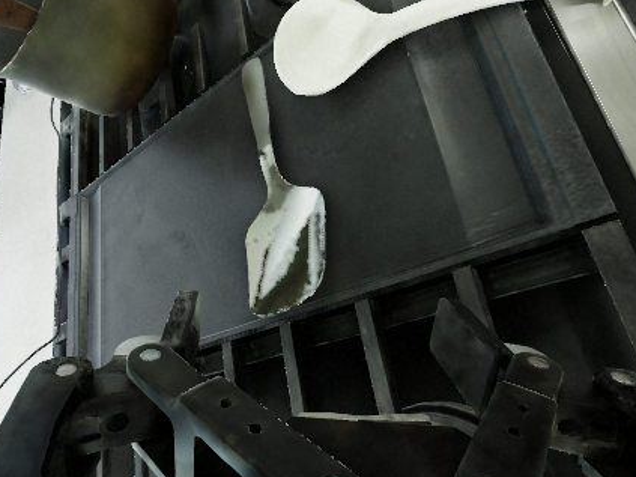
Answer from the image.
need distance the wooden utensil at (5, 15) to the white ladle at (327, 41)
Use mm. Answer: 253mm
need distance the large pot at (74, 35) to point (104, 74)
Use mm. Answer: 45mm
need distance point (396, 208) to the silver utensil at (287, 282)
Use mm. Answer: 83mm
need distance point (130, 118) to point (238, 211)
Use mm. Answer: 227mm
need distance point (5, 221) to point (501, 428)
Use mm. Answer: 892mm
